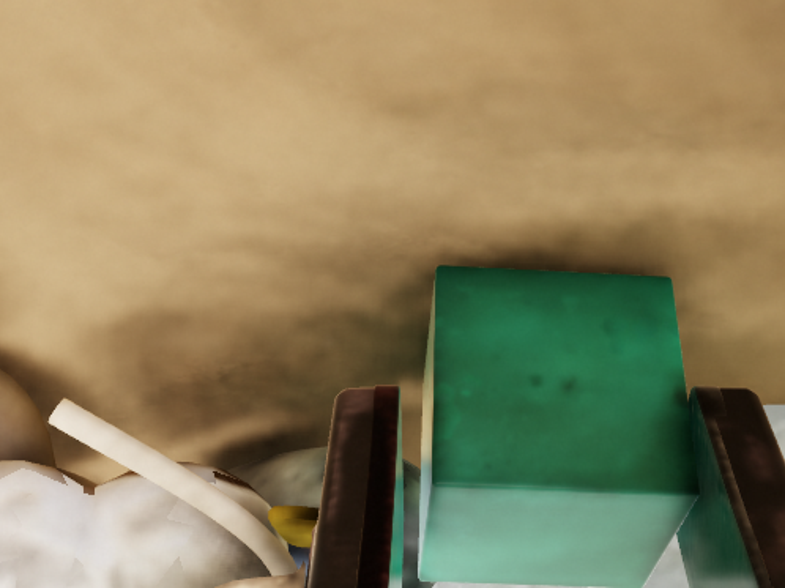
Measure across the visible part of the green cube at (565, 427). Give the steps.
Real size ≈ 3.0 cm
Endpoints: (422, 423), (691, 432)
Size in the image = sqrt((691 - 422)^2 + (432 - 423)^2) = 269 px
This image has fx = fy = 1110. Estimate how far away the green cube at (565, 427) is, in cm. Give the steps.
Distance = focal length * real size / size in the image = 1110 * 3.0 / 269 = 12.4 cm
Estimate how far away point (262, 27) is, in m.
0.10
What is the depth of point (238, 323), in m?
0.14
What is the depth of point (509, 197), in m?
0.12
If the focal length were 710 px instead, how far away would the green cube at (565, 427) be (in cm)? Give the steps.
Distance = focal length * real size / size in the image = 710 * 3.0 / 269 = 7.9 cm
